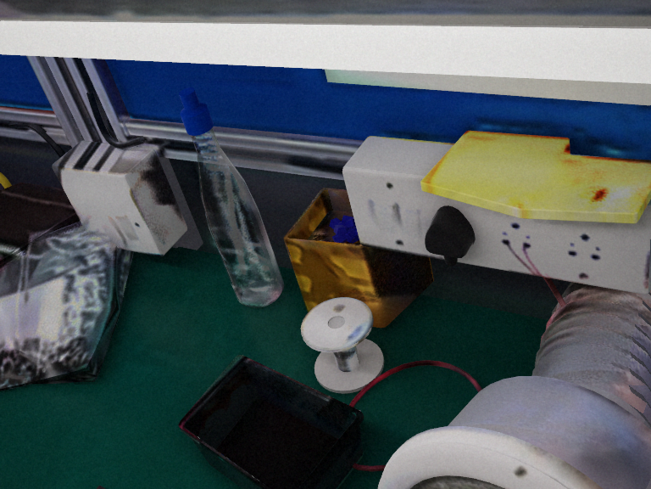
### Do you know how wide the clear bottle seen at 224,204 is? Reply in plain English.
Maybe 54 millimetres.

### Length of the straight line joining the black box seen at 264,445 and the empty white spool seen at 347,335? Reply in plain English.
Around 124 millimetres, point to point.

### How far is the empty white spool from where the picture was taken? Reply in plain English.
That's 709 millimetres.

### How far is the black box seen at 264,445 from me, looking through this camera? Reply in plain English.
I'd say 707 millimetres.

